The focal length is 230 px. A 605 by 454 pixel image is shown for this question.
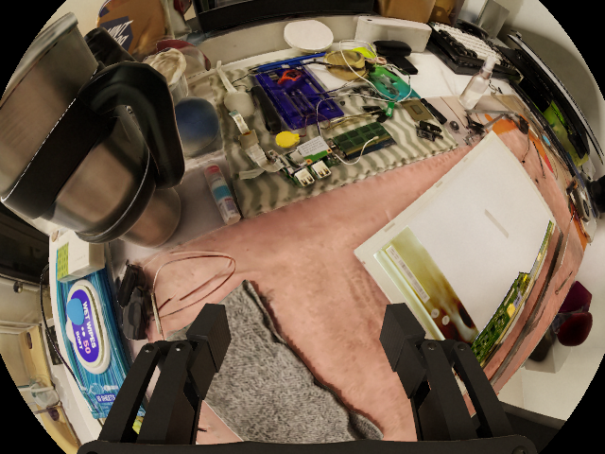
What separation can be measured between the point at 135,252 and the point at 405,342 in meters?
0.25

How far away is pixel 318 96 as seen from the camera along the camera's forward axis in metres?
0.25

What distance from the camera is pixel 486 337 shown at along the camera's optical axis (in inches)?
6.11

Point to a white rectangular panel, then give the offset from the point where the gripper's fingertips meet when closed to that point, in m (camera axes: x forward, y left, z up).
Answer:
(502, 229), offset (0.114, -0.236, 0.036)

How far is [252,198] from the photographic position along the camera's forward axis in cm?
20.9

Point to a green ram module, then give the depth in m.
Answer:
(355, 141), 0.226 m

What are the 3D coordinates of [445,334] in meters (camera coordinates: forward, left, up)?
(0.160, -0.130, -0.097)

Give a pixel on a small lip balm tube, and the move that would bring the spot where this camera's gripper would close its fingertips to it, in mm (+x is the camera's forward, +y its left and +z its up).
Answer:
(224,204), offset (114, 71, 58)

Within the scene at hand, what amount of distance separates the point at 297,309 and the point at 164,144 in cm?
15.6

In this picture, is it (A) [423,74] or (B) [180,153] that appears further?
(A) [423,74]

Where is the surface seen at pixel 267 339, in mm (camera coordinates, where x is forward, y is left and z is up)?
(163, 27, -89)

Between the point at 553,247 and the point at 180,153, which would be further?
the point at 553,247

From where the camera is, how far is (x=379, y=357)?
0.540 feet

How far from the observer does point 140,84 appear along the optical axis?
62mm

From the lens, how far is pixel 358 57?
0.26 meters

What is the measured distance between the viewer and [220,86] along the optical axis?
269mm

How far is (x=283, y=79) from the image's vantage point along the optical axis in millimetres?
267

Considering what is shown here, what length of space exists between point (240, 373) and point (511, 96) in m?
0.76

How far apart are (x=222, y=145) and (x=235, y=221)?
4.03 inches

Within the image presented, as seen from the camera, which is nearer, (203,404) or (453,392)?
(453,392)
